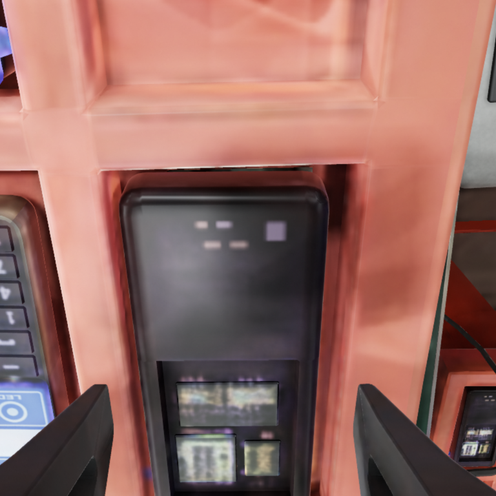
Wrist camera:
How far apart are the jaw tips and the black phone seen at (x=196, y=258), in millimetres? Number only. -> 34
What move do the gripper fingers need, in their own frame, to reach pixel (x=413, y=293), in millimetres? -> 43 right, 14 up and 23 forward
Is the arm lined up on pixel (x=19, y=279), give or take 40 millimetres? -> No
How far would the fingers have to move in a straight line to touch pixel (x=46, y=3), in millimetres? Number only. -> 87
Pixel (x=19, y=279) — how far ahead of the fingertips along the approach axis, in millimetres? Number only. -> 21
